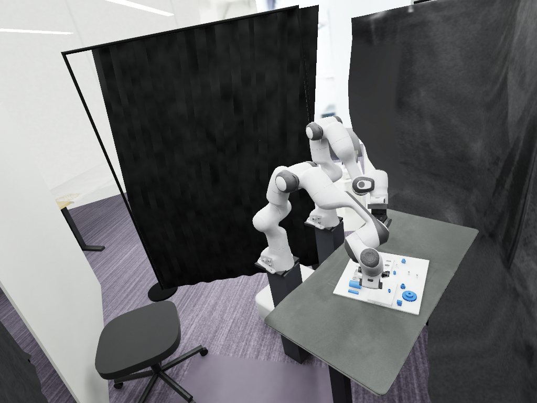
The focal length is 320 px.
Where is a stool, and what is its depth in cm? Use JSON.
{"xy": [125, 338], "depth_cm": 189.4}
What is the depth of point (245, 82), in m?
2.19
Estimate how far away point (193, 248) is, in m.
2.79
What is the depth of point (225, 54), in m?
2.11
